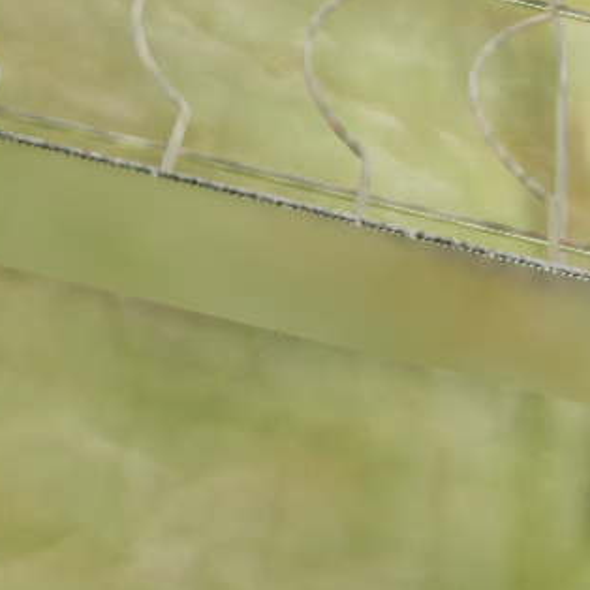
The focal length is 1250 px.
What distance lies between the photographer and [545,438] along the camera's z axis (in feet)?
0.86

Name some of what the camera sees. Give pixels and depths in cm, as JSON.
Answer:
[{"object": "silver dish rack", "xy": [49, 203], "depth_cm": 20.2}]

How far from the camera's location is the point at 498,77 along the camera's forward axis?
0.34 meters

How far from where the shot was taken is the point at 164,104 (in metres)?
0.31

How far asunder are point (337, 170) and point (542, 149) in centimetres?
5.9

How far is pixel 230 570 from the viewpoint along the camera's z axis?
23.1cm

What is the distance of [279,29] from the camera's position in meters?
0.34

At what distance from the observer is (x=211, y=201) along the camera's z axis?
0.642ft

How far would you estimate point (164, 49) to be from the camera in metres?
0.33

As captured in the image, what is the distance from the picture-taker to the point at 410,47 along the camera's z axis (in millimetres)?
346

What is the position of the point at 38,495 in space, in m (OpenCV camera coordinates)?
(-0.048, 0.037, 0.234)

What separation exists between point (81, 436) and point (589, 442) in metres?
0.11

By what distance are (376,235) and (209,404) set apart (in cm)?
7.3

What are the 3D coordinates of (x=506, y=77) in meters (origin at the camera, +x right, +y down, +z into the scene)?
(0.059, -0.061, 0.345)
